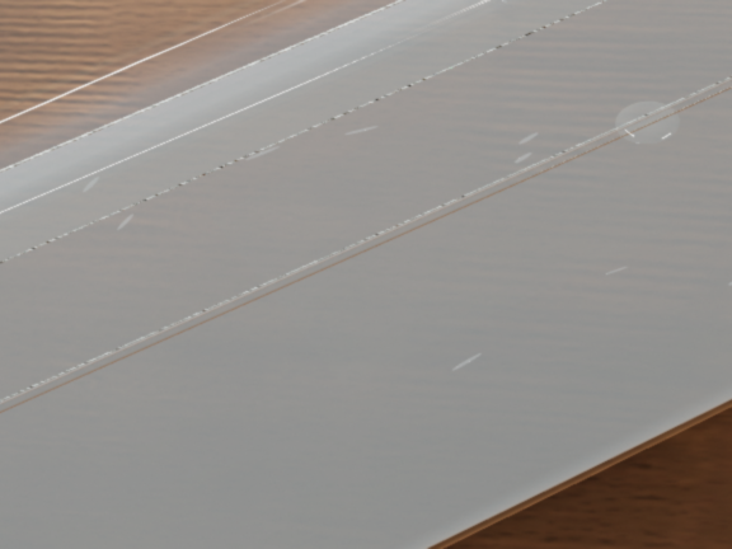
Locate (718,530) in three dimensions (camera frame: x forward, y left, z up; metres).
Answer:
(0.413, -0.048, -0.035)

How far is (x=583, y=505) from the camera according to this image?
1.372ft

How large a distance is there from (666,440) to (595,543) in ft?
0.069

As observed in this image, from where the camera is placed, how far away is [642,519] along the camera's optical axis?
1.363 feet

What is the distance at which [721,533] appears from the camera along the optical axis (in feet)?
1.352

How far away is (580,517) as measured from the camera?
41.7 centimetres

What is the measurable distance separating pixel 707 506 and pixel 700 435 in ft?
0.043

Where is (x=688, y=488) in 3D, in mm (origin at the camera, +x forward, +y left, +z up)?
(418, -44, -30)

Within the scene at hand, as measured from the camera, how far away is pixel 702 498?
41.7cm

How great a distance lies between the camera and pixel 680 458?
16.64 inches

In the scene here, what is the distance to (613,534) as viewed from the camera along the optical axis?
41.4 centimetres

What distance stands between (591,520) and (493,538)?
0.014 m

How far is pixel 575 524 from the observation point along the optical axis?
416 millimetres

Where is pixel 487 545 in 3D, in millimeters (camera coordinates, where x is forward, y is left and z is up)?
(415, -17, -37)

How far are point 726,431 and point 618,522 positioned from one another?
2.2cm

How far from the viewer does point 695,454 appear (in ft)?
1.387
